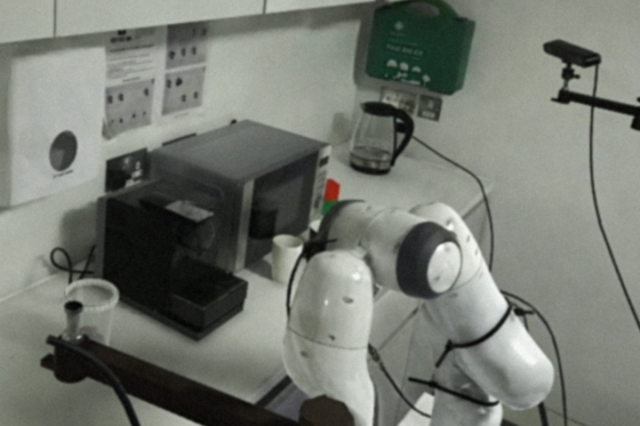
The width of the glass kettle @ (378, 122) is 0.19 m.
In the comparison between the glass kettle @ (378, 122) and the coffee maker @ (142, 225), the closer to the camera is the coffee maker.
